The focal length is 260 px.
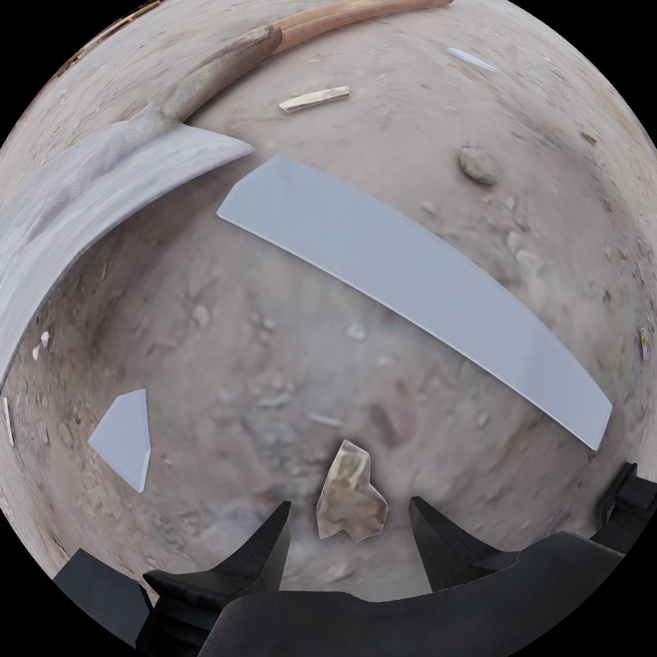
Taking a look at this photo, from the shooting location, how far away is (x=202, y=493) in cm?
11.3

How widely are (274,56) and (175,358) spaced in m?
0.287

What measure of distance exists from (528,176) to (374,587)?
12.30 inches

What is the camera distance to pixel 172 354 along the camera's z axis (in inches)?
4.75

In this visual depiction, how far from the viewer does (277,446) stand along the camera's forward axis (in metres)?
0.116

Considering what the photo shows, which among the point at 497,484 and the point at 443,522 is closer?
the point at 443,522

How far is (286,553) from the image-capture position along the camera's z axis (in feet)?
0.278

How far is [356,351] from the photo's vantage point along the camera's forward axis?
0.120 metres

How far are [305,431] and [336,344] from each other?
0.045 meters

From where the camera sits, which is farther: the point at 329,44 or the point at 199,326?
the point at 329,44

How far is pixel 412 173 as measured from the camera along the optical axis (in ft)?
0.427

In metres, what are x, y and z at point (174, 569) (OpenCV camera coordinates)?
(-0.114, 0.178, 0.105)

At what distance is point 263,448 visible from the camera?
0.380 feet

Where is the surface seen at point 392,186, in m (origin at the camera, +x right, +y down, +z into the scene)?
(0.037, -0.082, 0.129)

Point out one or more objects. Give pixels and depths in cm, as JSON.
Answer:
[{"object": "small tan strip", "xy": [291, 103], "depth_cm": 13.3}, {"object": "pebble", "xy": [482, 166], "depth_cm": 11.9}, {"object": "shovel", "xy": [73, 210], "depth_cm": 8.8}, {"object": "long blue-grey strip", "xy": [293, 221], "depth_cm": 12.1}, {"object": "small grey shard", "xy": [123, 447], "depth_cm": 10.9}, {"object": "irregular brown fragment", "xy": [362, 515], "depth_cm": 10.6}]

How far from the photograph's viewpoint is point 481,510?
110 millimetres

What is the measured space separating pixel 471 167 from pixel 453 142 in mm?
32

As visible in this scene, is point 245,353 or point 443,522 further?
point 245,353
